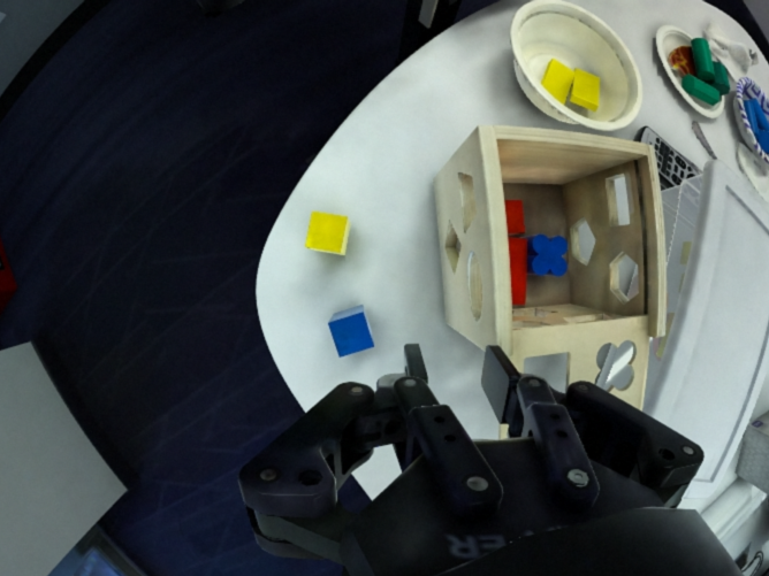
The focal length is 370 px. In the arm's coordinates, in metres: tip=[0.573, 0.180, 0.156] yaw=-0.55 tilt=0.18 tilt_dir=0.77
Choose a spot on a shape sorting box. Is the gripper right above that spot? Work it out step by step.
Shape sorting box: pixel (479, 300)
Going straight down, the gripper lands at: (408, 314)
Gap right in the image: about 0.040 m
Gap up in the image: about 0.023 m
Image right, in the arm's axes = (cos(yaw), sin(yaw)) = (cos(-0.55), sin(-0.55)) = (0.853, -0.523)
Image up, in the arm's axes = (-sin(yaw), cos(yaw)) = (0.523, 0.853)
Move = gap right * image right + gap up * image up = 0.040 * (0.853, -0.523) + 0.023 * (0.523, 0.853) = (0.046, -0.001) m
Goal = tip + move = (0.573, 0.180) + (0.046, -0.001) = (0.619, 0.179) m
Length of the move = sqrt(0.046^2 + (-0.001)^2) = 0.046 m
Lined up (within 0.02 m)? 0.046 >= 0.02, so no
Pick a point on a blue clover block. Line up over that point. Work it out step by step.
Blue clover block: pixel (539, 255)
Going straight down, the gripper lands at: (408, 314)
Gap right in the image: about 0.105 m
Gap up in the image: about 0.061 m
Image right, in the arm's axes = (cos(yaw), sin(yaw)) = (cos(-0.55), sin(-0.55)) = (0.853, -0.523)
Image up, in the arm's axes = (-sin(yaw), cos(yaw)) = (0.523, 0.853)
Move = gap right * image right + gap up * image up = 0.105 * (0.853, -0.523) + 0.061 * (0.523, 0.853) = (0.121, -0.003) m
Goal = tip + move = (0.573, 0.180) + (0.121, -0.003) = (0.694, 0.177) m
Length of the move = sqrt(0.121^2 + (-0.003)^2) = 0.121 m
Lined up before the move (within 0.02 m)? 0.121 >= 0.02, so no
